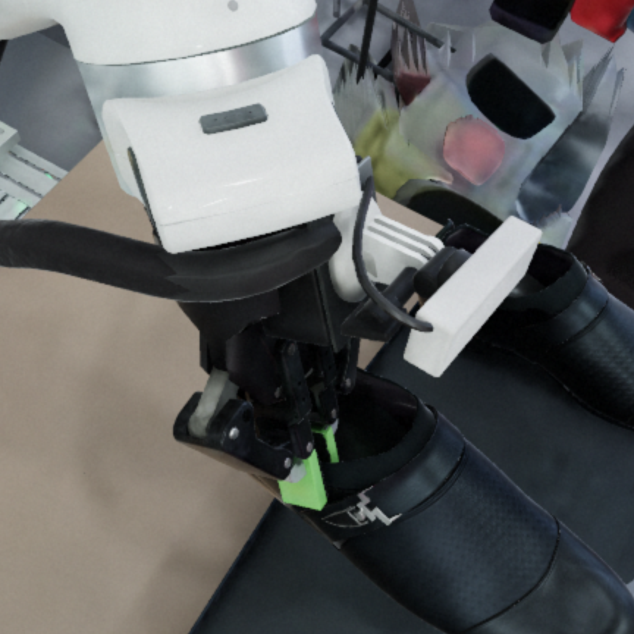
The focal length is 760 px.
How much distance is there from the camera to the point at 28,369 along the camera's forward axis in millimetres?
666

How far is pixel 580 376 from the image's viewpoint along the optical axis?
0.547 meters

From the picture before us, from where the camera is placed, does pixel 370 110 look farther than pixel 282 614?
Yes

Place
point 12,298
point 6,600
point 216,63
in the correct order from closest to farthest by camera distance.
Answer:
point 216,63
point 6,600
point 12,298

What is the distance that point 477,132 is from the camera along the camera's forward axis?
71.76 inches

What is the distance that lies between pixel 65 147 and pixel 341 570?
5.477 ft

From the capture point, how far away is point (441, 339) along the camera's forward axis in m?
0.242

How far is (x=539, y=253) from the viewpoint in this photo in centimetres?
58.8

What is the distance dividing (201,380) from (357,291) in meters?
0.400

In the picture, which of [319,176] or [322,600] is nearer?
[319,176]

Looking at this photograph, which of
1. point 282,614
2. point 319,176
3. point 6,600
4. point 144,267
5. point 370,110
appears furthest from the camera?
point 370,110

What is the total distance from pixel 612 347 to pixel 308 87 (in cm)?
36.1

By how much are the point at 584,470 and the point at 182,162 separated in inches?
16.59

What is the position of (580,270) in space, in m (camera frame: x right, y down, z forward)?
(0.189, -0.033, 0.535)

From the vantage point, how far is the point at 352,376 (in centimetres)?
39.5

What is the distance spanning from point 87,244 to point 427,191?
1.211 metres

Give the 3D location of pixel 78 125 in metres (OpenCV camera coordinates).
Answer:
(-0.590, -0.475, 1.993)

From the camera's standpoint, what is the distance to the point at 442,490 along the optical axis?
0.386 metres

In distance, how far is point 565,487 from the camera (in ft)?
1.759

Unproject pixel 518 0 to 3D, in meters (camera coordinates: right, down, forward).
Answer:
(0.368, -0.571, 1.391)

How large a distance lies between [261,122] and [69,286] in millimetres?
512

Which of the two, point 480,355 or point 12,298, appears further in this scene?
point 12,298

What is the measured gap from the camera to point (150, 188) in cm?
22.7
